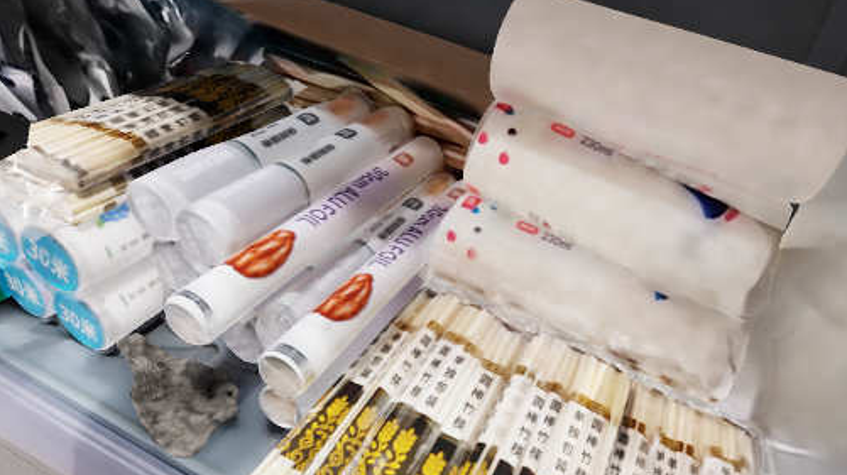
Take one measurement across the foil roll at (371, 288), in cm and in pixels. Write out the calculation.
Actual size ≈ 3.3 cm
Edge pixels: (355, 272), (387, 304)
Size in pixels = √((387 - 355)² + (304 - 272)²) = 45 px
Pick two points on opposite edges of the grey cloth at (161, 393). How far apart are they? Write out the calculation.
Actual size ≈ 5.4 cm
Edge pixels: (137, 417), (195, 360)
Size in pixels = √((195 - 137)² + (417 - 360)²) = 81 px
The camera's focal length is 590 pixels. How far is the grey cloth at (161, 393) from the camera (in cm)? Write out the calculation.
Depth = focal length × actual size / size in pixels = 590 × 5.4 / 81 = 39.3 cm
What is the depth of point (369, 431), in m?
0.34
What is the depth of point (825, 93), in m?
0.33
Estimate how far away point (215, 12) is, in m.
0.56
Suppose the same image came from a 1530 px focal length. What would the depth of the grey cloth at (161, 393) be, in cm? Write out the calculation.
Depth = focal length × actual size / size in pixels = 1530 × 5.4 / 81 = 102.0 cm
